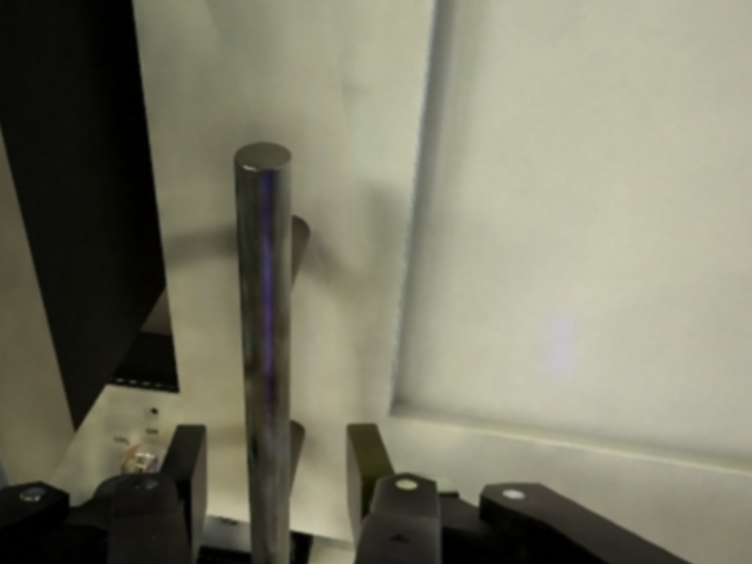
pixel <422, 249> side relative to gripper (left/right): Right.
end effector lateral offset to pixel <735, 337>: Right by 11.6 cm.
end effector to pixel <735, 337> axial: 0.7 cm.
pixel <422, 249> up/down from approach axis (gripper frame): Up by 5.2 cm.
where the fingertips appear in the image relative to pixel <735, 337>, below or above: Below.
